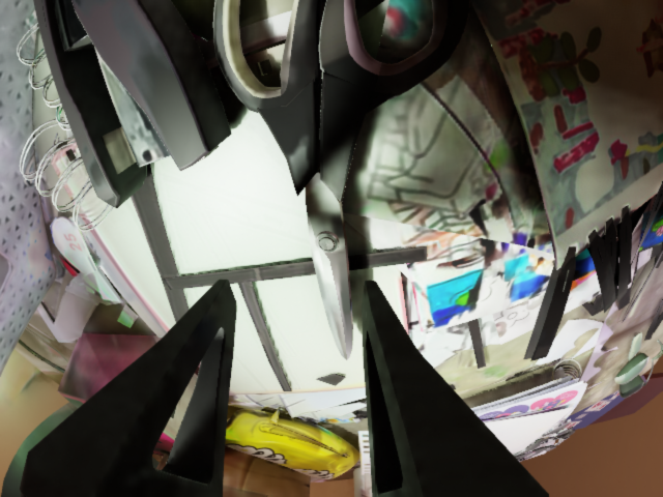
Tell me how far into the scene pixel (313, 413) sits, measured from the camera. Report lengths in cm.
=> It's about 26.3 centimetres away.
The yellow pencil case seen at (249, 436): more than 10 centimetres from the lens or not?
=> yes
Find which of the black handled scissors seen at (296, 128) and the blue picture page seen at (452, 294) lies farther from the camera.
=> The blue picture page, by depth.
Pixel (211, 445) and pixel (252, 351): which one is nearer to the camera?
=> Closer: pixel (211, 445)
